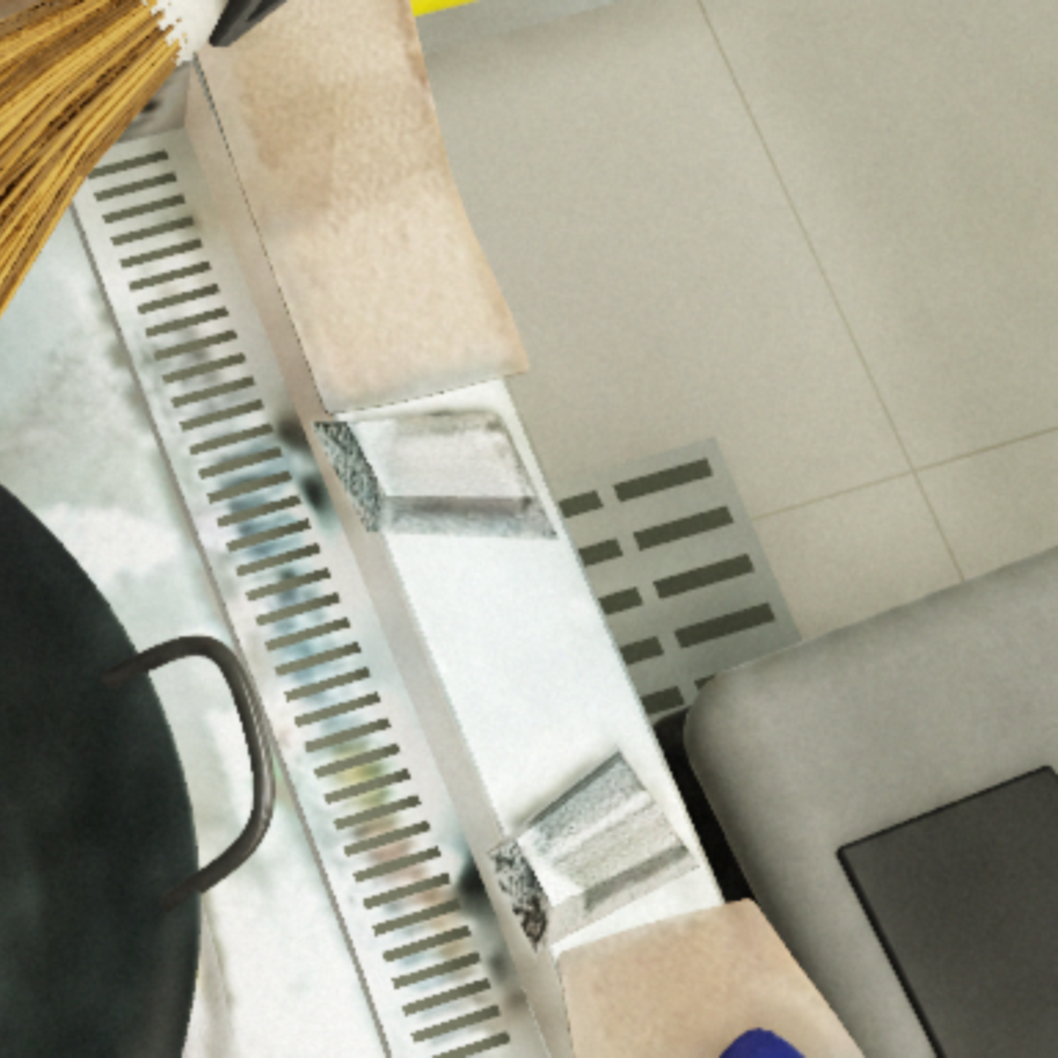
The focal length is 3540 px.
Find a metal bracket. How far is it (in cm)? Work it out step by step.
Location: (571, 858)
Opposite edges: (509, 904), (658, 805)
Span in the image = sqrt((658 - 509)^2 + (904 - 805)^2) = 179 px
Real span: about 7.4 cm
Distance = focal length * real span / span in the image = 3540 * 7.4 / 179 = 146.3 cm
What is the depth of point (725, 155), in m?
2.553
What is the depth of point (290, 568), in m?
1.578
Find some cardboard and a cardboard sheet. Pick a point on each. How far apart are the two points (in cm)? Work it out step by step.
Cardboard: at (367, 257), depth: about 158.0 cm
Cardboard sheet: at (701, 957), depth: about 146.5 cm
Offset across the image: about 32.8 cm
Depth offset = 158.0 - 146.5 = 11.5 cm
Straight-line distance = sqrt(offset across the image^2 + depth offset^2) = sqrt(32.8^2 + 11.5^2) = 34.8 cm
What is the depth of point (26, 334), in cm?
161.2
